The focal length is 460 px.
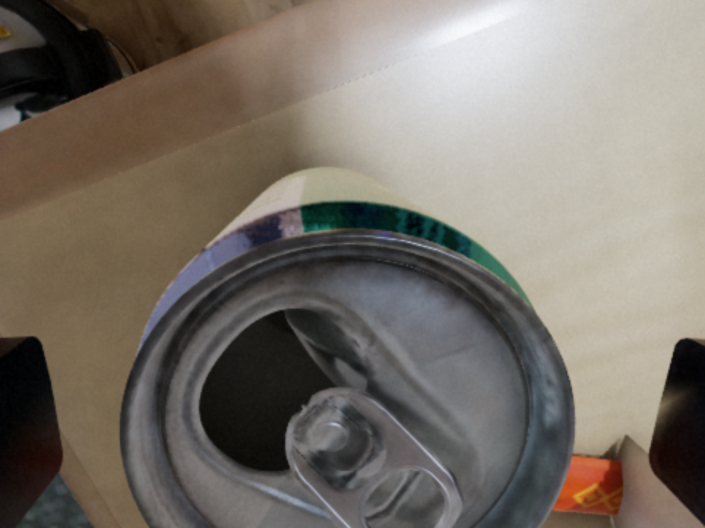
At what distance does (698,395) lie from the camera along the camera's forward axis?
61mm

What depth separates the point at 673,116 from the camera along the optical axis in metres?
0.154

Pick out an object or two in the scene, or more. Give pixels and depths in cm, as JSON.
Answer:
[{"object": "beverage can", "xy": [332, 414], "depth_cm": 5.4}]

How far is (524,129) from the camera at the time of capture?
15.1 cm

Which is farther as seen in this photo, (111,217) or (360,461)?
(111,217)

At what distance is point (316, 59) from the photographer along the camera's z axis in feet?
0.459

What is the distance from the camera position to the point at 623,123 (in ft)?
0.502

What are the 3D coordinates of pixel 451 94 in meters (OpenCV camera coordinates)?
(0.030, -0.052, 0.146)

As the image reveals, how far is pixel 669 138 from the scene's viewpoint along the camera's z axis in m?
0.155

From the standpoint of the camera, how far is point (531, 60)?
0.146 meters

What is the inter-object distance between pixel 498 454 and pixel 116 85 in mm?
148

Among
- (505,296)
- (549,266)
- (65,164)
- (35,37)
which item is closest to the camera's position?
(505,296)

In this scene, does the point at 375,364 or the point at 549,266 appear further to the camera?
the point at 549,266

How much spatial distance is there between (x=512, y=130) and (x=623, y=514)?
0.152m

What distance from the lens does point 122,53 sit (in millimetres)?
773

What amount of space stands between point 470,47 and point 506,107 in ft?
0.070

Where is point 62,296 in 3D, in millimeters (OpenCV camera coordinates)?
(-102, 11, 151)

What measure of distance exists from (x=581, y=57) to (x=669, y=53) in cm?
2.6
